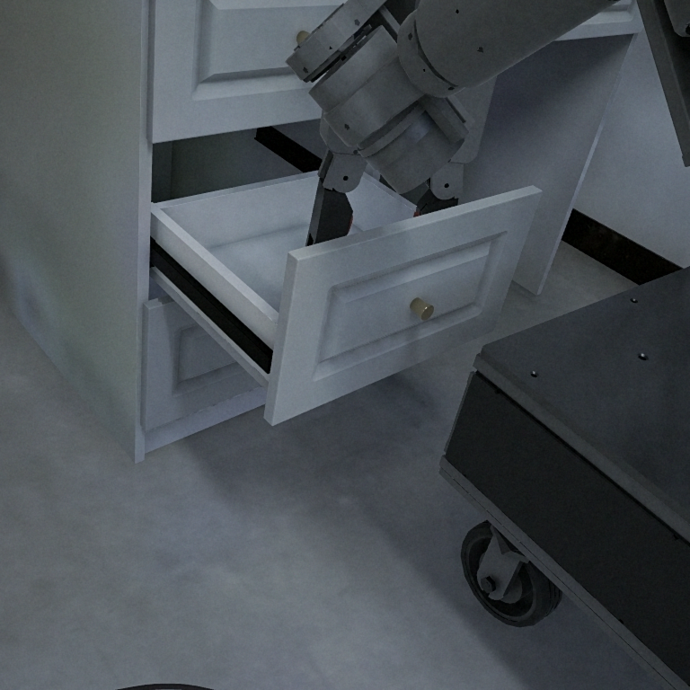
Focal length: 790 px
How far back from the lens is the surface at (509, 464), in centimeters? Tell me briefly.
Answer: Roughly 83.1 cm from the viewpoint.
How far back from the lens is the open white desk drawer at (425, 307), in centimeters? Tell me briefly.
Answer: Roughly 90.0 cm from the viewpoint.
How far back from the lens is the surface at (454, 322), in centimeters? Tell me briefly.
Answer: Roughly 101.1 cm from the viewpoint.
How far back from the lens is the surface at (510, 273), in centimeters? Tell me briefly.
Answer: Roughly 103.3 cm from the viewpoint.
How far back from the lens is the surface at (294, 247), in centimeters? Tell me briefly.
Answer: Roughly 111.9 cm from the viewpoint.
